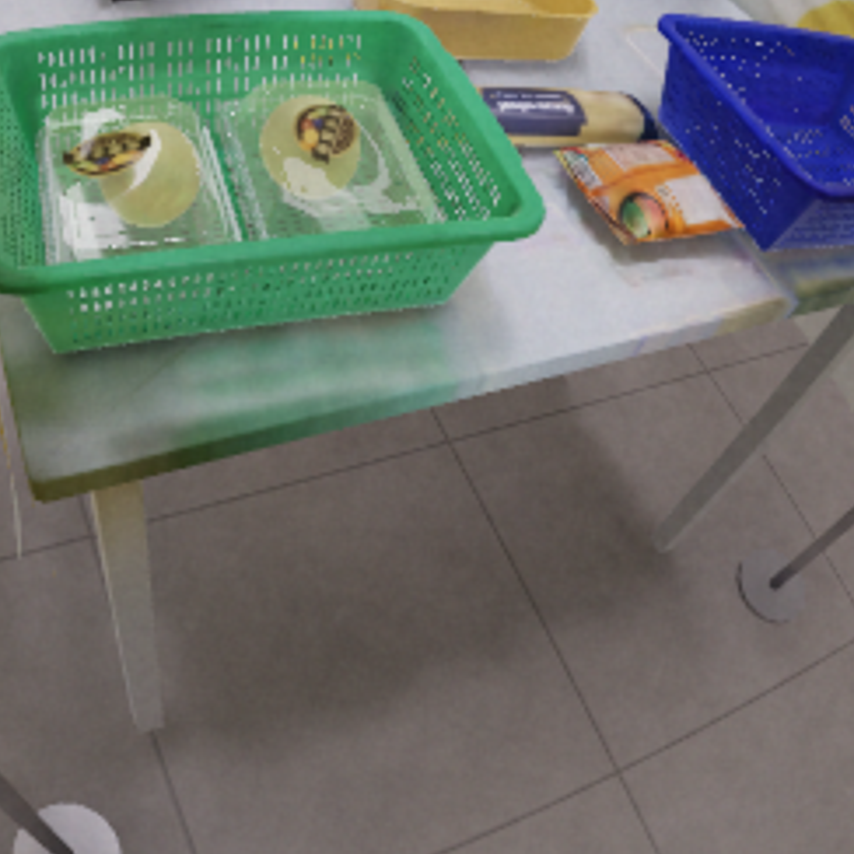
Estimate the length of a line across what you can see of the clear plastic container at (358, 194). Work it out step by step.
Real size ≈ 12.7 cm
Edge pixels: (227, 164), (408, 147)
Apparent size = √((408 - 227)² + (164 - 147)²) = 182 px
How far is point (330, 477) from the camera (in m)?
1.411
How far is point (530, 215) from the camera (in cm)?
53.4
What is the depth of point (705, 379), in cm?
167.3
